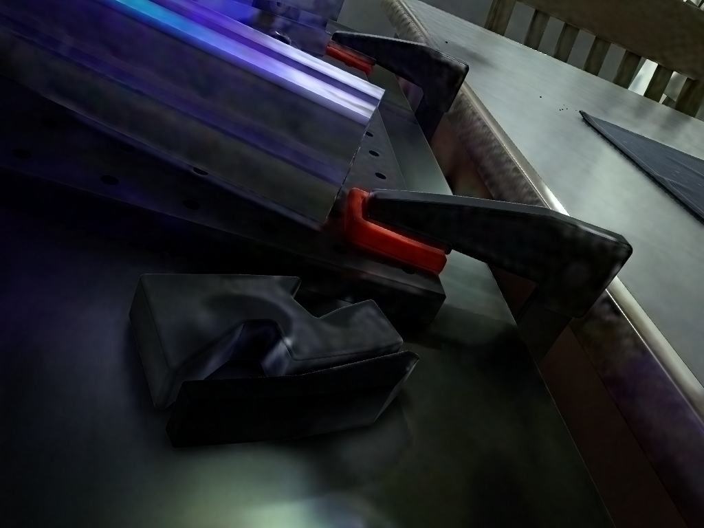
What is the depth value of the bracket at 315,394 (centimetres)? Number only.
14.3
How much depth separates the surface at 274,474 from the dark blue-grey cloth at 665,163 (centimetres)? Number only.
37.8
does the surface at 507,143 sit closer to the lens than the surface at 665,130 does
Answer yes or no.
Yes.
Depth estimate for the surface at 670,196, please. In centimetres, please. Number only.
43.6
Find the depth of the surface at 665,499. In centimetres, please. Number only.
24.6
